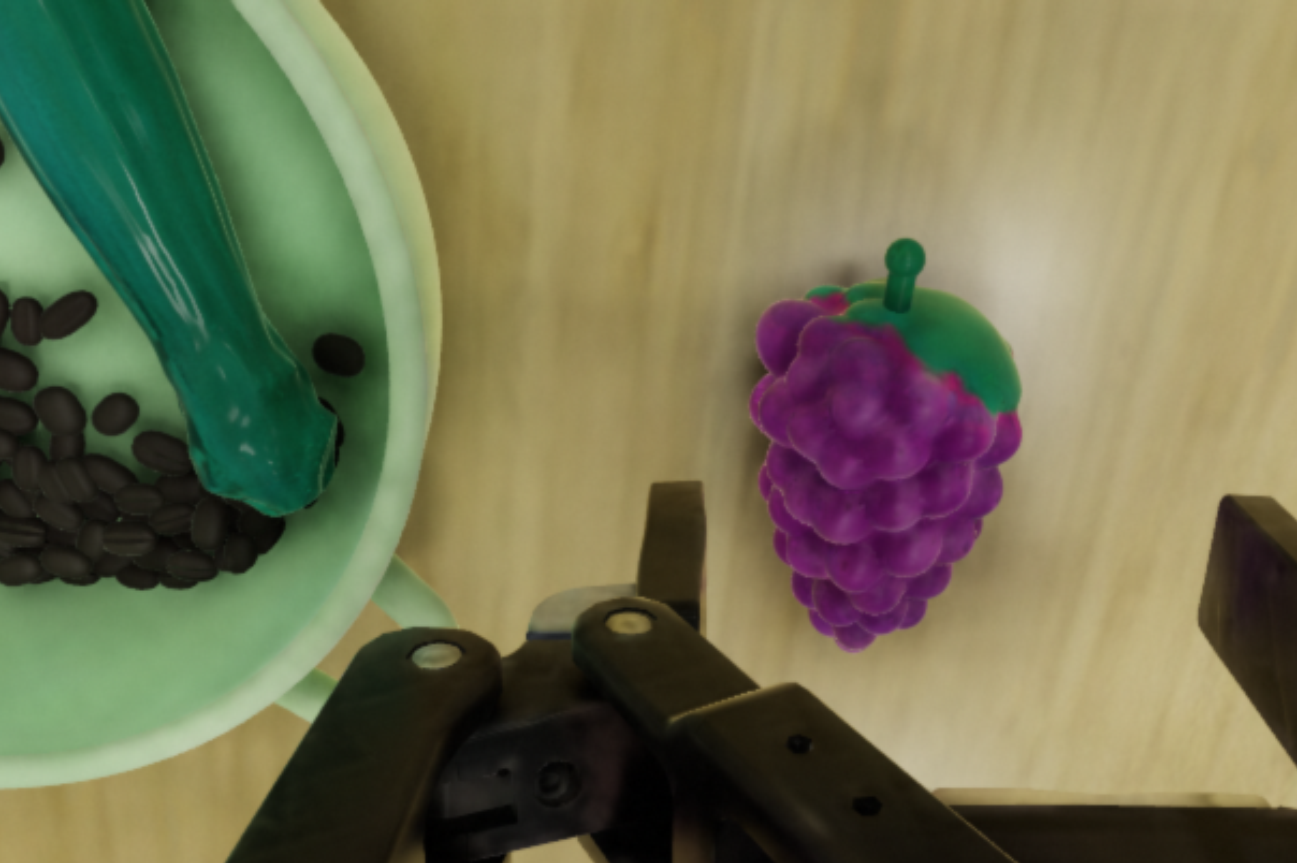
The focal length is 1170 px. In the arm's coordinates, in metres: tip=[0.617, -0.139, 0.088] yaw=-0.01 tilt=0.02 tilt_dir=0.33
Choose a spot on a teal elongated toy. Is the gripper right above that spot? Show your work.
Teal elongated toy: at (110, 185)
Spot straight below the gripper: (922, 467)
Gap right in the image ~ -0.129 m
Gap up in the image ~ 0.040 m
Image right, in the arm's axes = (cos(yaw), sin(yaw)) = (cos(-0.01), sin(-0.01)) = (1.000, -0.010)
Image up, in the arm's axes = (-sin(yaw), cos(yaw)) = (0.010, 1.000)
Move = gap right * image right + gap up * image up = -0.129 * (1.000, -0.010) + 0.040 * (0.010, 1.000) = (-0.129, 0.041) m
Goal = tip + move = (0.617, -0.139) + (-0.129, 0.041) = (0.488, -0.098) m
Length of the move = sqrt((-0.129)**2 + 0.041**2) = 0.135 m
Lined up (within 0.02 m)? 0.135 >= 0.02, so no
